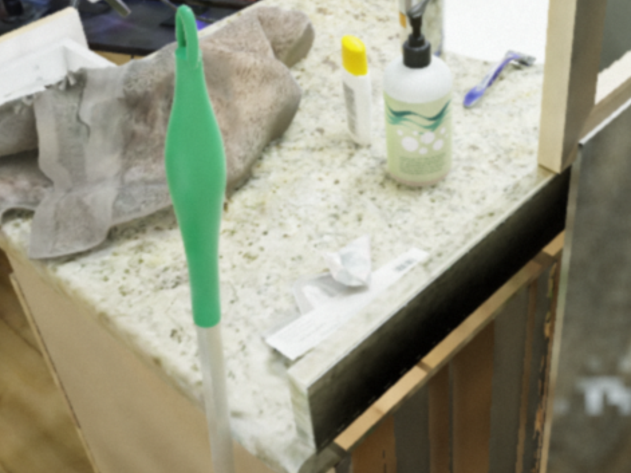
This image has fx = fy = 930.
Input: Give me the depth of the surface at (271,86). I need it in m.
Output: Roughly 0.962 m.
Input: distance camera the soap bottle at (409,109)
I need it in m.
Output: Looks like 0.861 m.
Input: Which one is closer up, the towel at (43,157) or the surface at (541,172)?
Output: The surface at (541,172), by the look of it.
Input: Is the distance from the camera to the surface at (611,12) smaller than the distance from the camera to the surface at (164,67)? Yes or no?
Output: yes
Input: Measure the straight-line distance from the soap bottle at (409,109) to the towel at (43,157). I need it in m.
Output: Close to 0.369 m.
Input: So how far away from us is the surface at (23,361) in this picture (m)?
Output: It's roughly 1.959 m from the lens.
